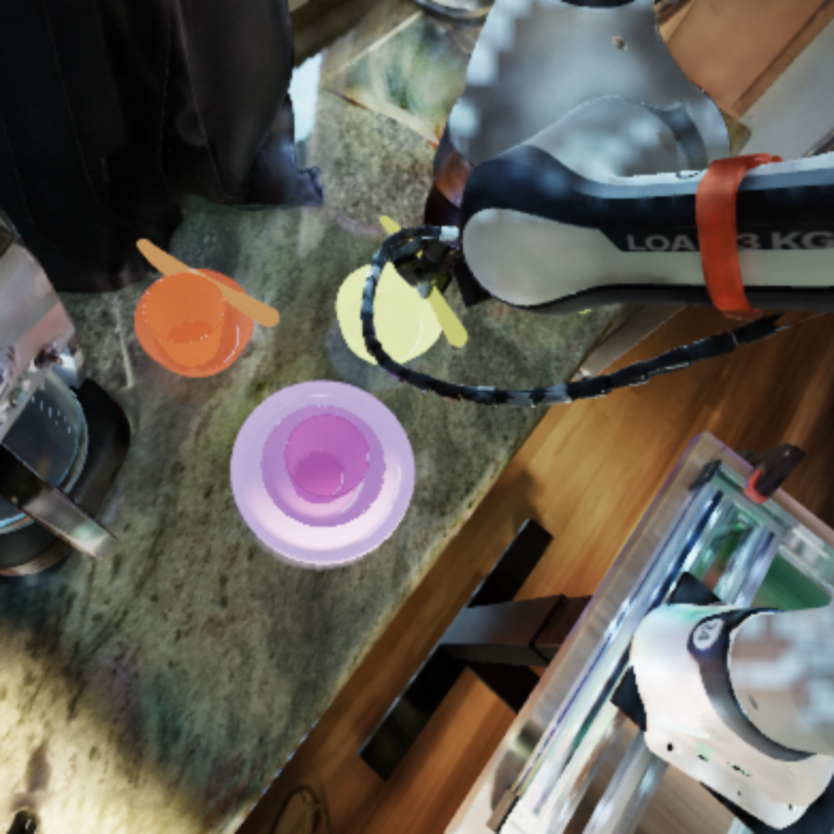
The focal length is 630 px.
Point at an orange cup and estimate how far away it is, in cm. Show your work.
Pixel: (182, 308)
Endpoints: (164, 278), (215, 355)
Size in the image = √((215 - 164)² + (355 - 278)²) = 92 px
Real size ≈ 9.2 cm
Distance from the camera = focal length × real size / size in the image = 630 × 9.2 / 92 = 63.0 cm
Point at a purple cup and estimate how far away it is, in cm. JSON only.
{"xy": [323, 476], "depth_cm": 64.2}
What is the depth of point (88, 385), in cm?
62.1
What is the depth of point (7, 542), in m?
0.553
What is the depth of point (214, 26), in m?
0.620
